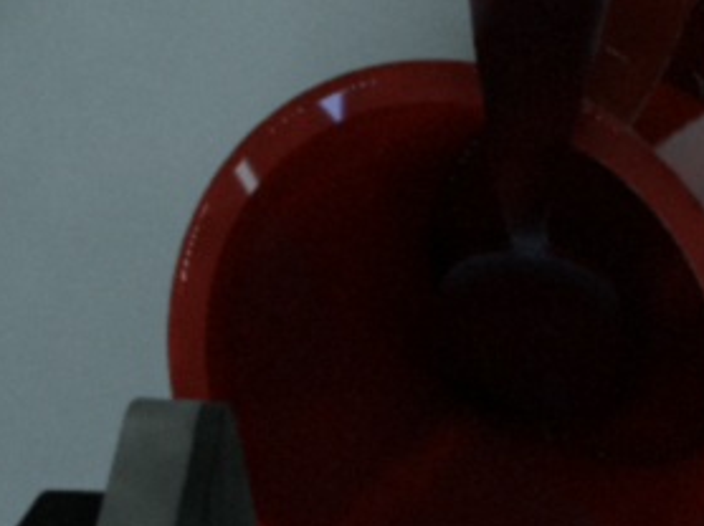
Input: the camera and the metal utensil at (522,347) less than 60 cm apart? Return JSON.
Output: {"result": true}
Input: Report the depth value at pixel (424,299). Answer in centimeters. Return JSON.
Output: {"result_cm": 26.5}
Input: Give me the depth of pixel (11,489). Answer in centimeters. Return JSON.
Output: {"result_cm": 33.8}
Input: distance camera pixel (439,127)
Answer in centimeters. Return JSON.
Output: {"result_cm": 23.4}
Input: I want to know how far pixel (84,216) is from the camera. Answer in centimeters. Return JSON.
Output: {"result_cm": 31.1}
Input: Depth estimate for pixel (257,451), please. Answer in centimeters. Return JSON.
Output: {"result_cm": 20.9}
Input: What's the camera's distance to pixel (259,276), in centimeters? Return JSON.
Output: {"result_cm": 21.0}
Input: How far away does pixel (634,56) sit from the point where this was shot, in centimeters? Return JSON.
Output: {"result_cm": 17.9}
